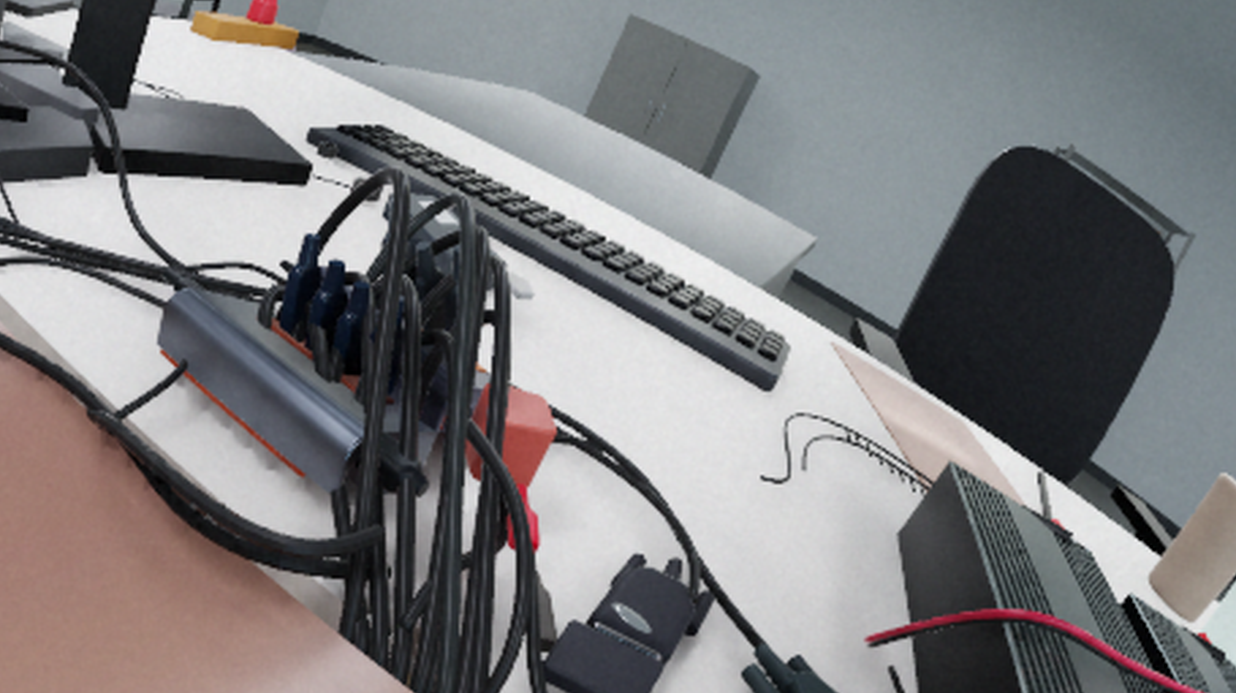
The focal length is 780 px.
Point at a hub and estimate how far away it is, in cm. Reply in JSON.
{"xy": [313, 414], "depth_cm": 23.3}
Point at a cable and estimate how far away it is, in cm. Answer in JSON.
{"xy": [101, 422], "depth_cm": 22.3}
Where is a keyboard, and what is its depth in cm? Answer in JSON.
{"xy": [365, 153], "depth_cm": 60.1}
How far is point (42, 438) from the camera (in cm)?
21.4
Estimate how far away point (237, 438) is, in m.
0.261
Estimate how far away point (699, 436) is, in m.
0.423
